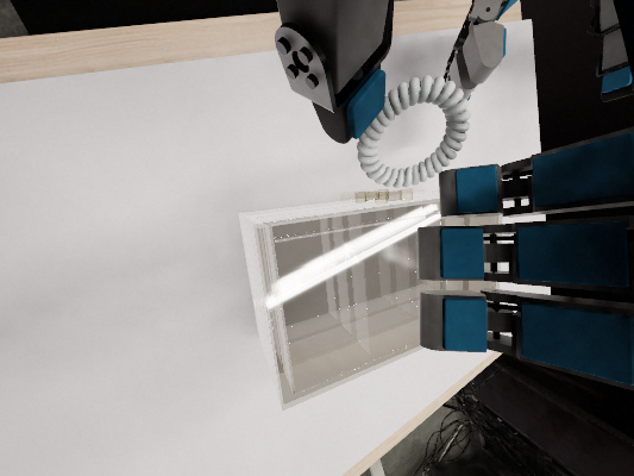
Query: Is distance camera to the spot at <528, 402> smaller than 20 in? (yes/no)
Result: no
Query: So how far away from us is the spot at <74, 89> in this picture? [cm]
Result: It's about 20.6 cm away.
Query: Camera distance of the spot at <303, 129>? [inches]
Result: Depth: 10.4 in.
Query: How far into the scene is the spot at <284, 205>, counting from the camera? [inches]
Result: 10.6 in from the camera.
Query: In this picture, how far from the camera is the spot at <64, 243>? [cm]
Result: It's about 21.8 cm away.
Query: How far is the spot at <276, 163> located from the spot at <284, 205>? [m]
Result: They're about 0.041 m apart.
